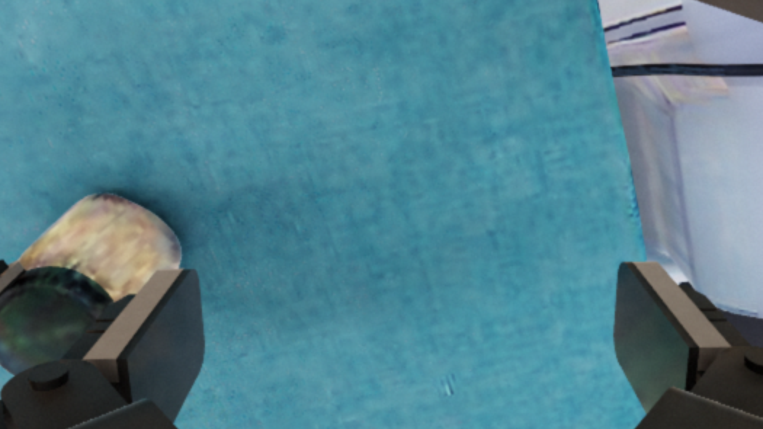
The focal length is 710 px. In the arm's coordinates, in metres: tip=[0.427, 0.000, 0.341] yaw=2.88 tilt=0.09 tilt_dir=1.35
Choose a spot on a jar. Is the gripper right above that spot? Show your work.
Jar: at (130, 249)
Where the gripper would land: (405, 42)
Offset right in the picture ≈ -0.162 m
Offset up in the picture ≈ -0.112 m
Picture right, in the arm's axes = (cos(yaw), sin(yaw)) = (cos(2.88), sin(2.88)) = (-0.966, 0.259)
Picture up, in the arm's axes = (-sin(yaw), cos(yaw)) = (-0.259, -0.966)
Move = offset right · picture right + offset up · picture up = -0.162 · (-0.966, 0.259) + (-0.112) · (-0.259, -0.966) = (0.185, 0.066) m
New position = tip + move = (0.427, 0.000) + (0.185, 0.066) = (0.612, 0.066) m
Length of the move = √(0.185² + 0.066²) = 0.196 m
Lined up (within 0.02 m)? 0.196 ≥ 0.02, so no
